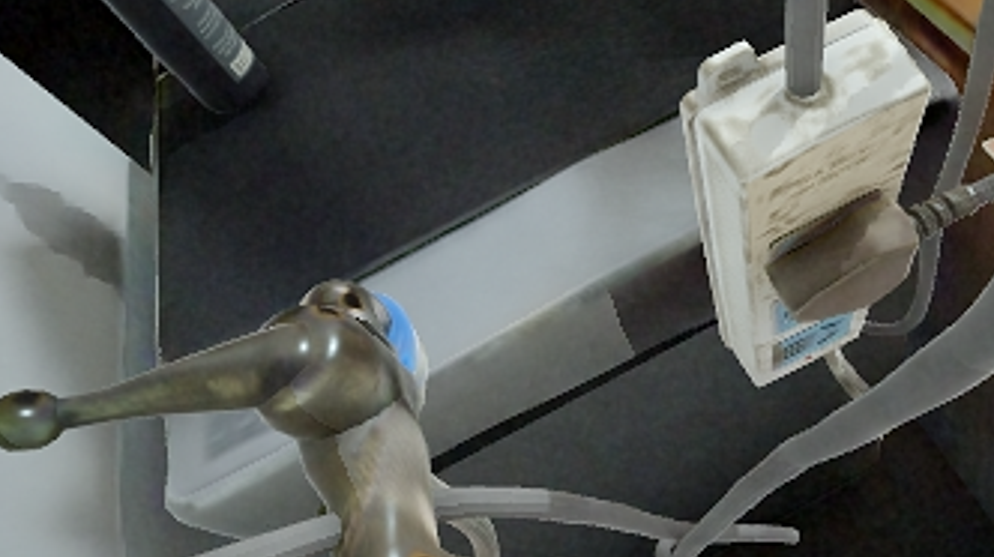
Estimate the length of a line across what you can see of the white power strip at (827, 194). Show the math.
Actual size: about 5.5 cm
Opposite edges: (697, 219), (900, 180)
Size in the image = sqrt((900 - 697)^2 + (219 - 180)^2) = 207 px
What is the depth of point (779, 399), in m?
0.73
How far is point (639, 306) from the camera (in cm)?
50.1
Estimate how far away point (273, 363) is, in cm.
15.4
